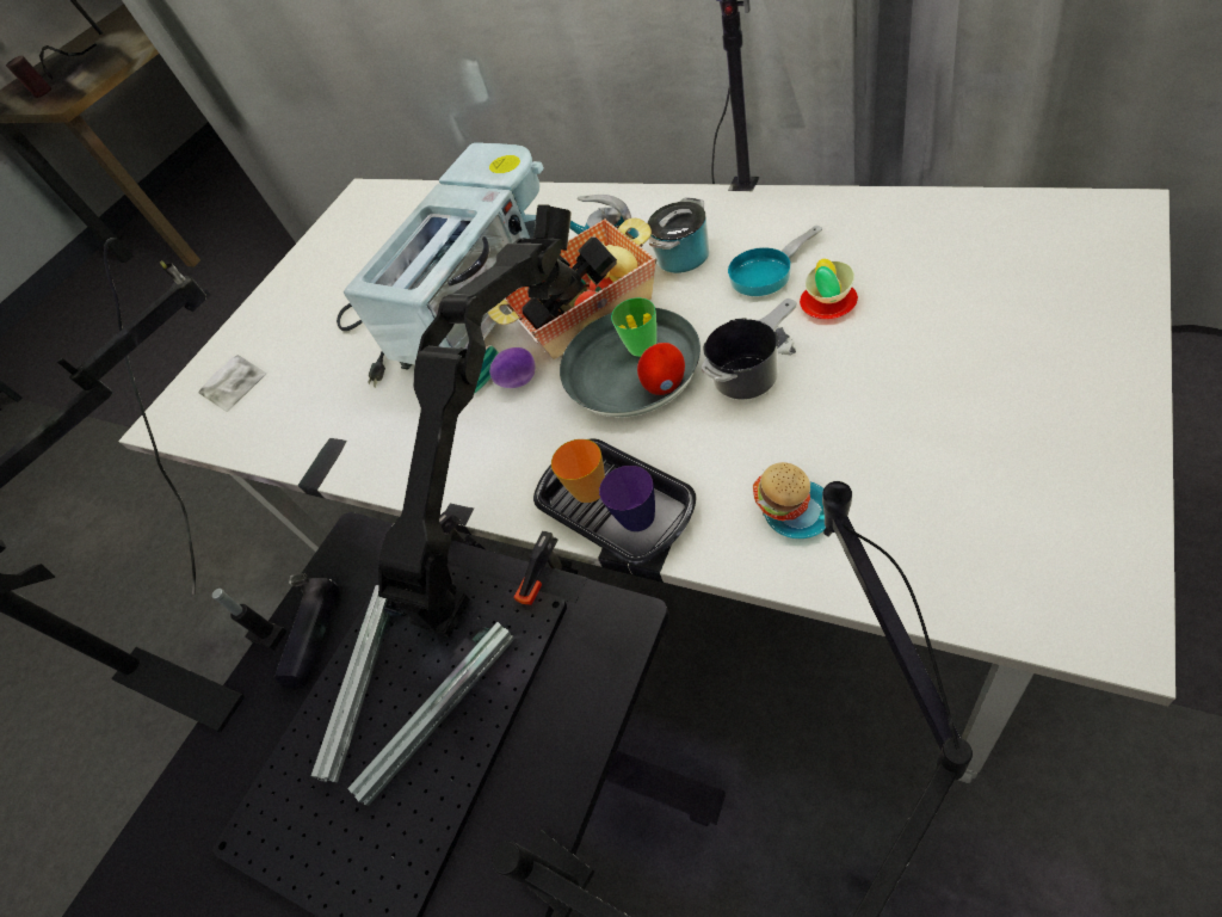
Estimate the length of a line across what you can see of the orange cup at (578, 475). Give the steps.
True size ≈ 9.4 cm
Endpoints: (578, 439), (578, 500)
Size in pixels = 500 - 439 = 61 px
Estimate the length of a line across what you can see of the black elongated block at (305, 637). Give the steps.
True size ≈ 16.2 cm
Endpoints: (298, 687), (315, 577)
Size in pixels = √((315 - 298)² + (687 - 577)²) = 111 px
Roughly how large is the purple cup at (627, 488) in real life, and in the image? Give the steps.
True size ≈ 9.5 cm
Endpoints: (627, 465), (627, 529)
Size in pixels = 529 - 465 = 64 px
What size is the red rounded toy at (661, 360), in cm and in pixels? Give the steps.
True size ≈ 8.6 cm
Endpoints: (661, 342), (661, 395)
Size in pixels = 395 - 342 = 53 px
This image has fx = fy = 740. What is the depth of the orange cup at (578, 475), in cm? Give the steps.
Distance = focal length · true size / size in pixels = 740 · 9.4 / 61 = 114.0 cm
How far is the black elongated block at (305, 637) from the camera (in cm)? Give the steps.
Distance = focal length · true size / size in pixels = 740 · 16.2 / 111 = 108.0 cm
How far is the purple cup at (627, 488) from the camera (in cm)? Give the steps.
Distance = focal length · true size / size in pixels = 740 · 9.5 / 64 = 109.8 cm
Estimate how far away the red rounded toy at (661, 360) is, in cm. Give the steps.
Distance = focal length · true size / size in pixels = 740 · 8.6 / 53 = 120.1 cm
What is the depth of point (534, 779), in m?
0.91
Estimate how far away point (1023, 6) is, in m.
1.55
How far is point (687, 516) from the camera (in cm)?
106.4
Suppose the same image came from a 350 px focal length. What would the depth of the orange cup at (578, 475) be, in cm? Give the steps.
Distance = focal length · true size / size in pixels = 350 · 9.4 / 61 = 53.9 cm
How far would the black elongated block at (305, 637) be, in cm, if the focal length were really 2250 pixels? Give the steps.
Distance = focal length · true size / size in pixels = 2250 · 16.2 / 111 = 328.4 cm
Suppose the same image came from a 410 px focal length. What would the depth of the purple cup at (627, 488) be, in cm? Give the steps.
Distance = focal length · true size / size in pixels = 410 · 9.5 / 64 = 60.9 cm
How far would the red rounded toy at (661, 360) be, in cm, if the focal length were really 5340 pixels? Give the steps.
Distance = focal length · true size / size in pixels = 5340 · 8.6 / 53 = 866.5 cm
